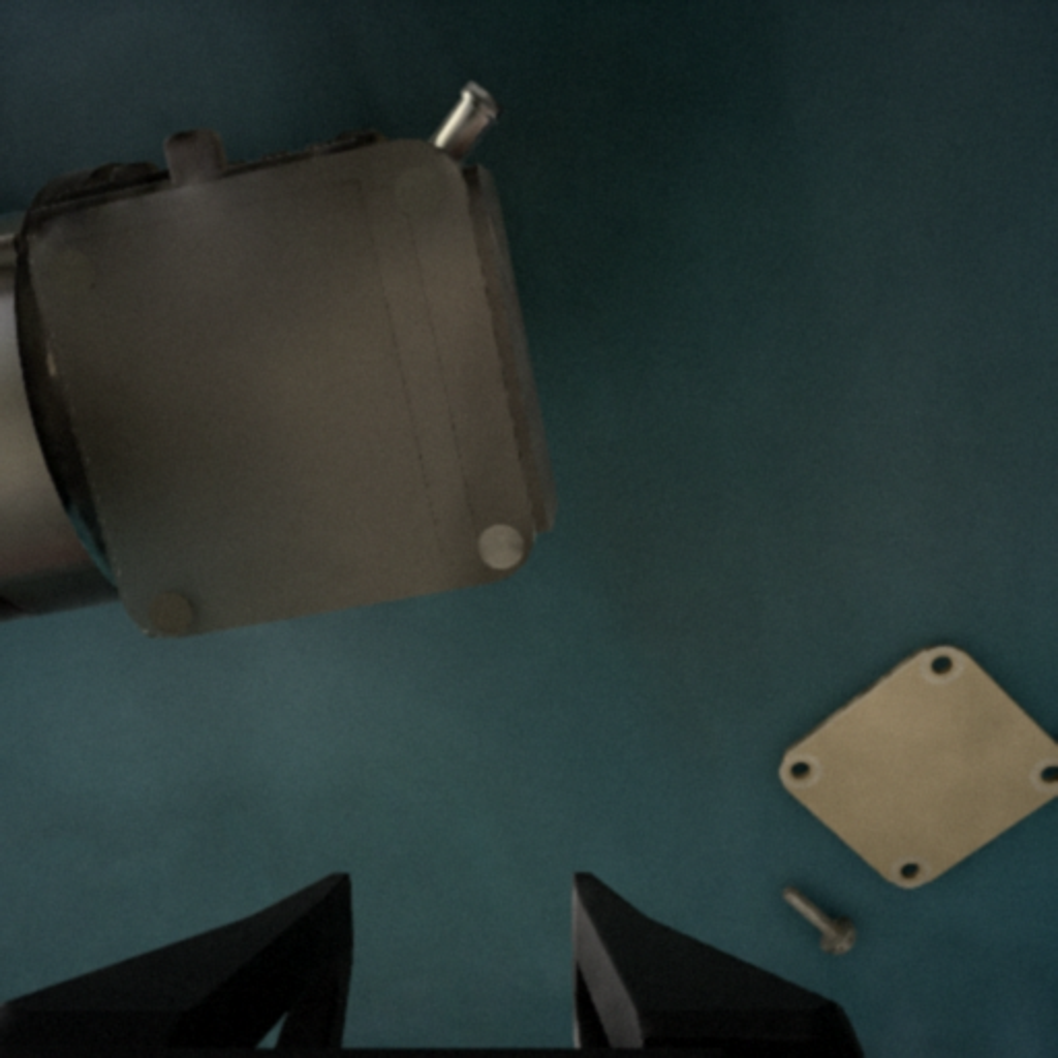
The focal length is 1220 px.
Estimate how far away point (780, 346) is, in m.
0.329
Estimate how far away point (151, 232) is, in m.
0.183
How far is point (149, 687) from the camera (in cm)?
38.0
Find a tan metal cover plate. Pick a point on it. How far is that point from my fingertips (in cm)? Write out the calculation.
Where the fingertips would meet: pixel (462, 912), depth: about 18.4 cm
Tan metal cover plate: pixel (914, 796), depth: about 38.3 cm
Forward = object depth - fingertip depth = 38.3 - 18.4 = 19.9 cm
Right of the fingertips: about 13.1 cm
Down from the fingertips: about 2.6 cm
Distance = sqrt(forward^2 + right^2 + down^2) = sqrt(19.9^2 + 13.1^2 + 2.6^2) = 24.0 cm
